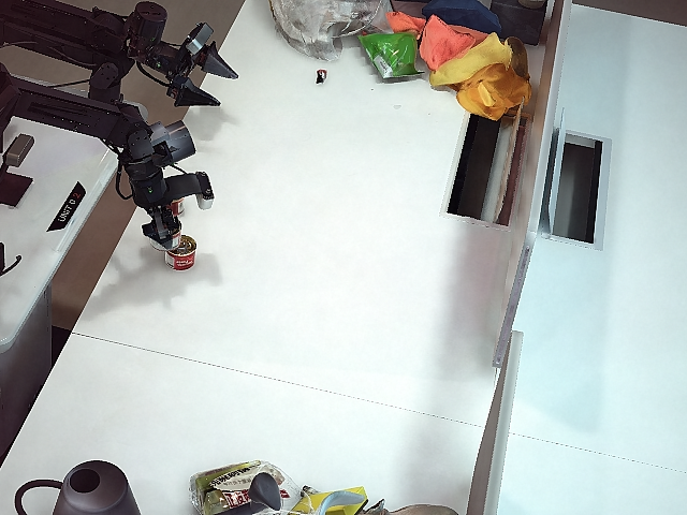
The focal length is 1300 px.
quick q: the point at (405,48) under 6 m from the cam? Return a boolean.
=> True
In terms of distance from the camera, by what margin does the coral cloth near (436,49) exceed the watering can near (105,490)? Answer in a sentence.
=> It's 1.08 m deeper.
I want to know how far the green packet near (399,56) is from the camera. Tell me briefly.
=> Somewhere near 2.79 m.
What's the depth of the point at (386,12) in this frame? Tell me briefly.
=> Around 2.89 m.
